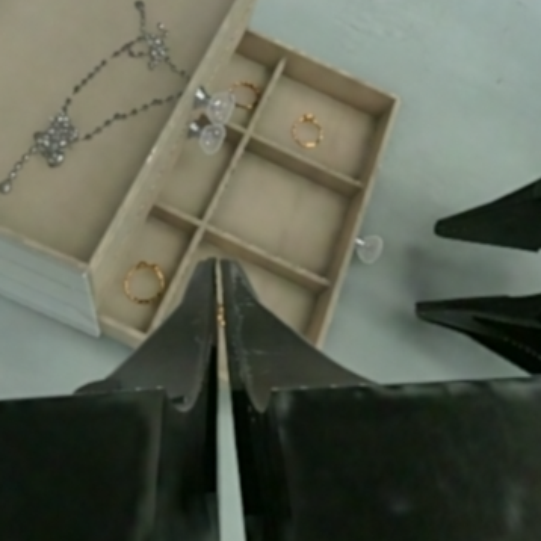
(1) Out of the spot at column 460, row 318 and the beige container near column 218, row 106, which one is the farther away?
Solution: spot at column 460, row 318
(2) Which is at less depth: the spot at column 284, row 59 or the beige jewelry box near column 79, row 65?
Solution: beige jewelry box near column 79, row 65
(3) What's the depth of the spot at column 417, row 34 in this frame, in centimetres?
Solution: 43.6
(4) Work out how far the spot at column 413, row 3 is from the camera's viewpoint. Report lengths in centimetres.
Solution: 44.8
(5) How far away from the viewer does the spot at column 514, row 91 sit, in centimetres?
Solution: 43.9
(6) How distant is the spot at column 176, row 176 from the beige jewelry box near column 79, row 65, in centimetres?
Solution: 11.1
